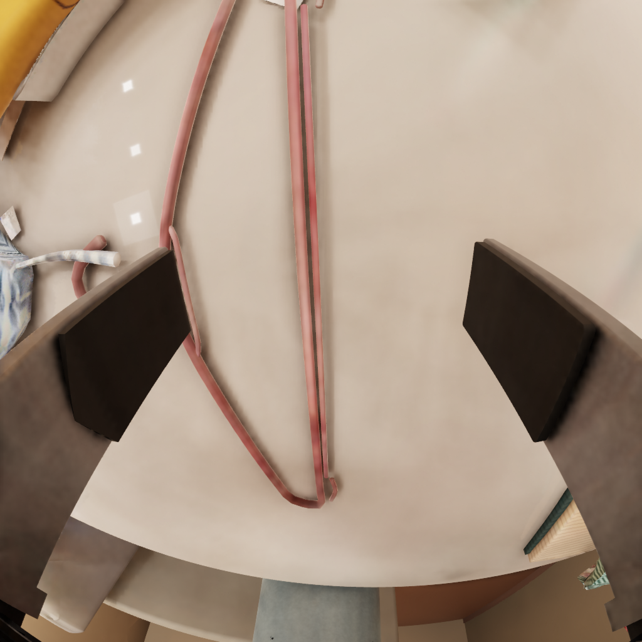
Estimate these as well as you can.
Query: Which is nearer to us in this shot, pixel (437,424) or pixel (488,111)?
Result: pixel (488,111)
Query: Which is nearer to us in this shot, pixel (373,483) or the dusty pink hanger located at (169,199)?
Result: dusty pink hanger located at (169,199)
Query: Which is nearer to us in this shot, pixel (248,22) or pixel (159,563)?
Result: pixel (248,22)
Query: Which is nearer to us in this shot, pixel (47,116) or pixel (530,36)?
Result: pixel (530,36)
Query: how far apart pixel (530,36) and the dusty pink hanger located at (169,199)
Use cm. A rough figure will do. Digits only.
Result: 18
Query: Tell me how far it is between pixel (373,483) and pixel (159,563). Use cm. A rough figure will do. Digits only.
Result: 103
